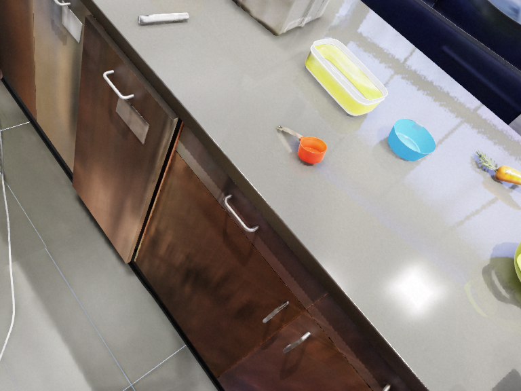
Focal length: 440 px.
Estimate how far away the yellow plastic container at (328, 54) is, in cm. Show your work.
Physical size ≈ 23.4 cm
Edge pixels: (312, 45), (374, 107)
Size in the image = sqrt((374 - 312)^2 + (107 - 45)^2) = 88 px
Depth = focal length * physical size / size in the image = 440 * 23.4 / 88 = 117.0 cm
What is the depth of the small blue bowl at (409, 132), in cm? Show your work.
Physical size ≈ 11.7 cm
Edge pixels: (390, 130), (433, 151)
Size in the image = sqrt((433 - 390)^2 + (151 - 130)^2) = 48 px
Depth = focal length * physical size / size in the image = 440 * 11.7 / 48 = 107.2 cm
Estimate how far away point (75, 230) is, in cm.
175.2
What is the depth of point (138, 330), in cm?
159.8
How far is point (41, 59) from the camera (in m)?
1.584
